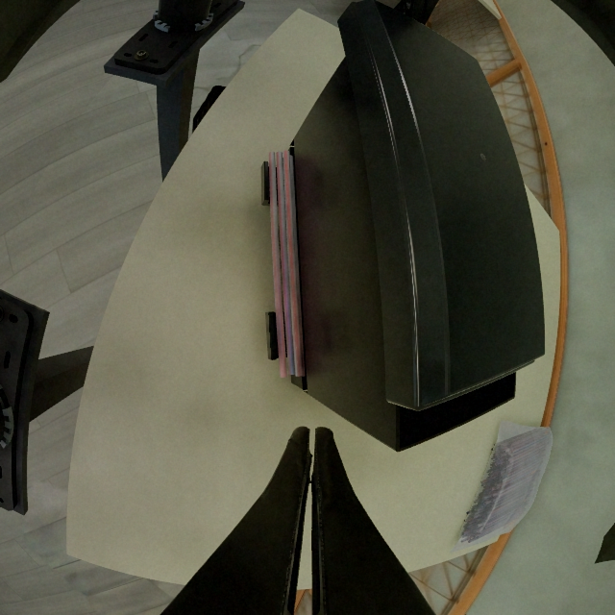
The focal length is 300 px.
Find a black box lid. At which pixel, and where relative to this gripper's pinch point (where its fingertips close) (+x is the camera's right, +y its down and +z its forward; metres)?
(452, 116), offset (0.070, -0.139, 0.021)

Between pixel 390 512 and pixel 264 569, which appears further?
pixel 390 512

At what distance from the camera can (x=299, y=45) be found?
0.997ft

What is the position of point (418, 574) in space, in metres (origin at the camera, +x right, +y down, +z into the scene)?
(0.334, 0.802, 0.603)

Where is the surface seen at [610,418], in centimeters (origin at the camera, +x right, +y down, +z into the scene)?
(63.9, 23.4, 36.5)

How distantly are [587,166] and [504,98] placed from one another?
2.008 feet

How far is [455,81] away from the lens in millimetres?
124

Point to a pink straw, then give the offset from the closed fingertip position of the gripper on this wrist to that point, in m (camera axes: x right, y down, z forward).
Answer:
(286, 163), offset (-0.019, -0.167, 0.141)

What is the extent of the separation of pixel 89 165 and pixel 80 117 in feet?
0.837

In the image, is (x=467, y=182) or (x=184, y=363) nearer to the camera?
(x=467, y=182)

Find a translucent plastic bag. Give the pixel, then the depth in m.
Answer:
[490,505], 0.350 m

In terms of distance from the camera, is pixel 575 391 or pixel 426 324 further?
pixel 575 391

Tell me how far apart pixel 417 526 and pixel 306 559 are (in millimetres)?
178

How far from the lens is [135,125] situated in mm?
855

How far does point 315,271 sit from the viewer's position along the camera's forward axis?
210 mm

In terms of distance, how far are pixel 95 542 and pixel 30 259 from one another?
3.212 ft

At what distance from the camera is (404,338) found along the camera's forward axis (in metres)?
0.113

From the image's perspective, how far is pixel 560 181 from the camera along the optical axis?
0.617m

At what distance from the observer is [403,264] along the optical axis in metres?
0.111

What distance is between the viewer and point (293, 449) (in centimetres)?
7.9
